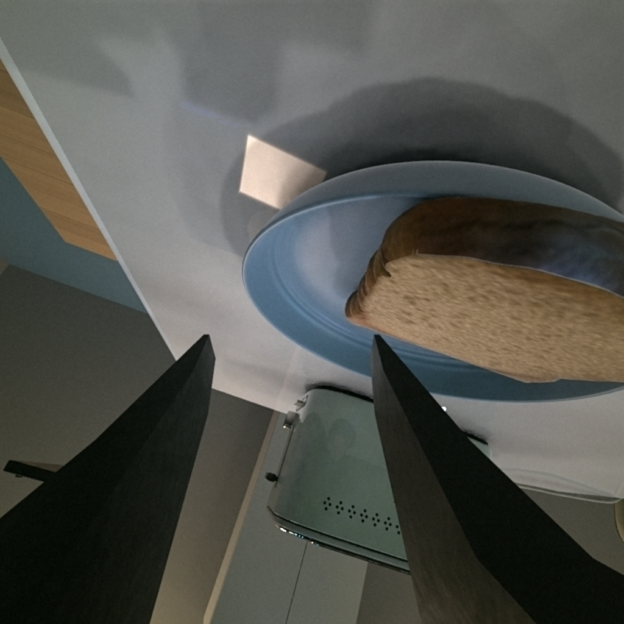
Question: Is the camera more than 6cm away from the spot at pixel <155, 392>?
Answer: yes

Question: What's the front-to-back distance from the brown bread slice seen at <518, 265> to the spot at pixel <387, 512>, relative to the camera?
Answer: 33.4cm

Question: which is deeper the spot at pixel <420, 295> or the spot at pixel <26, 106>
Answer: the spot at pixel <26, 106>

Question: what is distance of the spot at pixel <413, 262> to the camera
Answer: 11.2cm

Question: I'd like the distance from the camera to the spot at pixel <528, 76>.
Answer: 10.7cm

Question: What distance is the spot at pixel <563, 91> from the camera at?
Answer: 10.8cm

